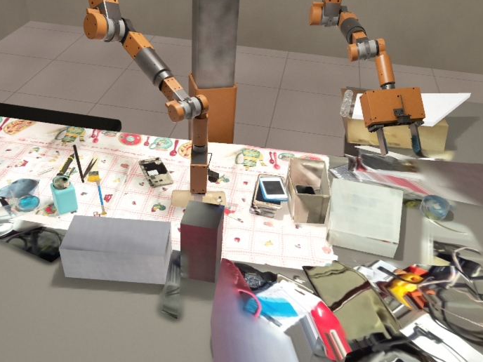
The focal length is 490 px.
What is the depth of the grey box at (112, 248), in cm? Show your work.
Physical size ≈ 25.3 cm
Edge pixels: (60, 245), (171, 253)
Apparent size = √((171 − 60)² + (253 − 245)²) = 111 px
Distance = focal length × physical size ÷ apparent size = 490 × 25.3 ÷ 111 = 111.7 cm
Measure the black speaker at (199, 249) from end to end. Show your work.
Physical size ≈ 18.8 cm
Edge pixels: (198, 279), (203, 202)
Apparent size = √((203 − 198)² + (279 − 202)²) = 77 px
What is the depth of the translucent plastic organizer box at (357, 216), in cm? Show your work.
Physical size ≈ 18.8 cm
Edge pixels: (327, 211), (400, 224)
Apparent size = √((400 − 327)² + (224 − 211)²) = 74 px
Distance = focal length × physical size ÷ apparent size = 490 × 18.8 ÷ 74 = 124.5 cm
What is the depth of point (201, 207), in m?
1.115
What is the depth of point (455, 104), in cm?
168.8
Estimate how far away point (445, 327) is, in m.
1.080
